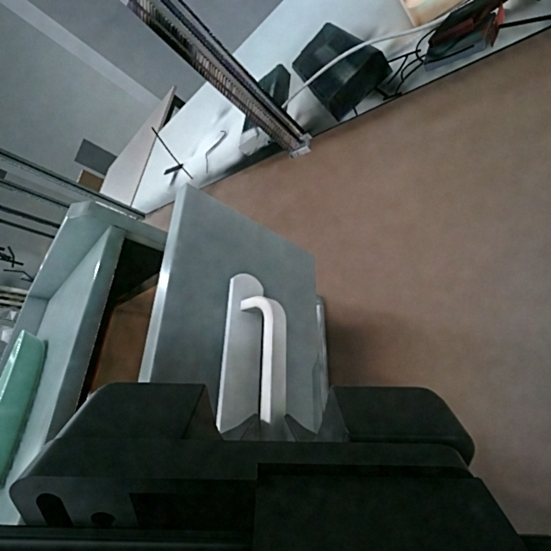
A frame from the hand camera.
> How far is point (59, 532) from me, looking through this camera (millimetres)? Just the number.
32
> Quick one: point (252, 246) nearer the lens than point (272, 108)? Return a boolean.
true
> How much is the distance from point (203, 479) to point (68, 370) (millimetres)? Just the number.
210
